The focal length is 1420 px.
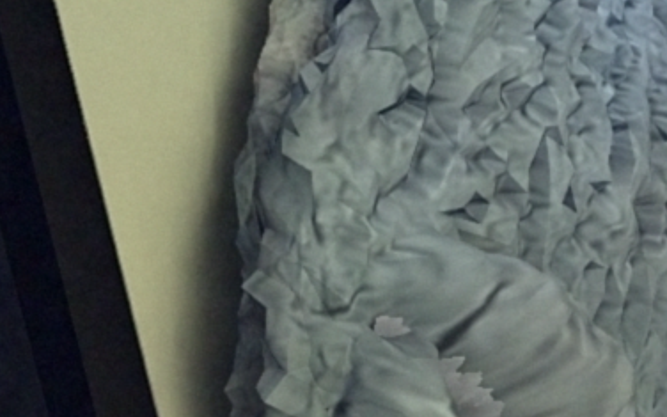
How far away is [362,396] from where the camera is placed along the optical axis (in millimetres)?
116

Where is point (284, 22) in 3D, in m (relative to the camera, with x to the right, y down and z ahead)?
(-0.005, -0.018, 0.135)

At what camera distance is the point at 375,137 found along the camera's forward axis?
0.401ft

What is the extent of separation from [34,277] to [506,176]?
0.09m

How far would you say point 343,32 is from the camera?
0.12m

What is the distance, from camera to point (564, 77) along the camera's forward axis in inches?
5.22

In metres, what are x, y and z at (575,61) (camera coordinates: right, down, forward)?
(0.023, -0.014, 0.136)

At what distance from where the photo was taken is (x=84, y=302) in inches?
5.91

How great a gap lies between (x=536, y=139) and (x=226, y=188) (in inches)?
1.36

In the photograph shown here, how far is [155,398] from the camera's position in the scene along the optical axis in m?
0.14

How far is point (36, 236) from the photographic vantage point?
7.74 inches

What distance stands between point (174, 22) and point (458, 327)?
0.158 ft

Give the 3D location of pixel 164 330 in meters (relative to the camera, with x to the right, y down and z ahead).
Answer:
(-0.017, 0.012, 0.139)

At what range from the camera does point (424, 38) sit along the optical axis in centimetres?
12.4

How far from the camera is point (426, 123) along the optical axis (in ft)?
0.41

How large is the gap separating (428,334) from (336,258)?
0.39 inches
